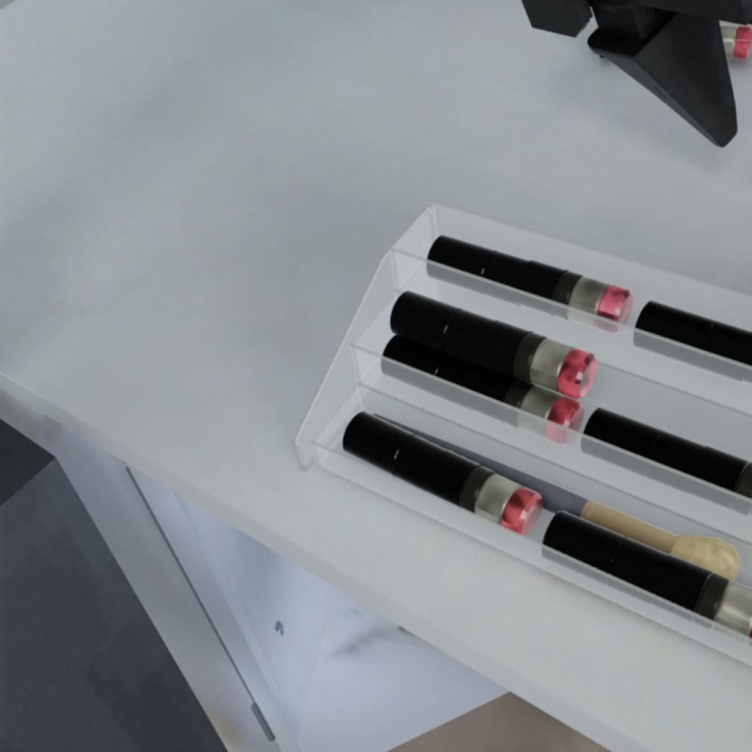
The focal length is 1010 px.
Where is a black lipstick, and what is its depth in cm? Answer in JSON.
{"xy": [461, 341], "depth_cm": 38.4}
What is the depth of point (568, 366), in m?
0.362
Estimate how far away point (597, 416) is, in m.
0.366
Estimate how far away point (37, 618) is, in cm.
47.1
